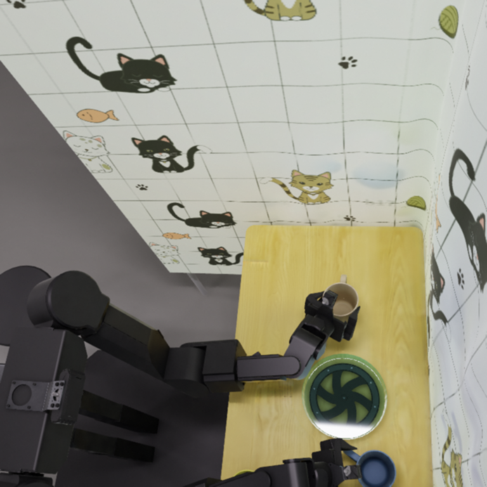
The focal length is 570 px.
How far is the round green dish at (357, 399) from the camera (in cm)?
134.1
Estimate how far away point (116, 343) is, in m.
1.227
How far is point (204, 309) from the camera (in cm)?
240.8
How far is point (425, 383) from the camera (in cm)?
142.3
